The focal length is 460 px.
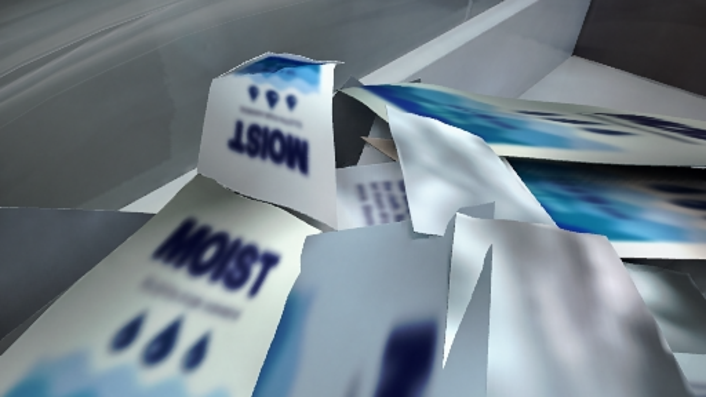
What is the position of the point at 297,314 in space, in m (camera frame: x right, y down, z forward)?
(-0.008, 0.017, 0.067)

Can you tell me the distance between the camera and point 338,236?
0.079m

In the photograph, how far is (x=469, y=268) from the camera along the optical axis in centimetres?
6.9

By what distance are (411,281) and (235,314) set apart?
2.6cm

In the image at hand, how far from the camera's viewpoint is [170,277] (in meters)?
0.068

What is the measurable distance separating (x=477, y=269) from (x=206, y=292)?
4.0 cm

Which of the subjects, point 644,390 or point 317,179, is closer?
point 644,390

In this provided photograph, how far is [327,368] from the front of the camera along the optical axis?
0.198 feet

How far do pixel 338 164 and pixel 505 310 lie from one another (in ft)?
0.288

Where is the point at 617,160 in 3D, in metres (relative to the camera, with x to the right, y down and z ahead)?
(0.055, -0.008, 0.097)

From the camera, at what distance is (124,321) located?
0.062 m

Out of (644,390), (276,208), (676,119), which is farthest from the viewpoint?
(676,119)

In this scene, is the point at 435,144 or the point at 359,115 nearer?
the point at 435,144

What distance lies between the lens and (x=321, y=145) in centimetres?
9.7

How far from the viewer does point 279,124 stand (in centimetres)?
10.1

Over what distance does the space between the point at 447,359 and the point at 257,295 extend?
0.029 metres

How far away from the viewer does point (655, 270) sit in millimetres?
86
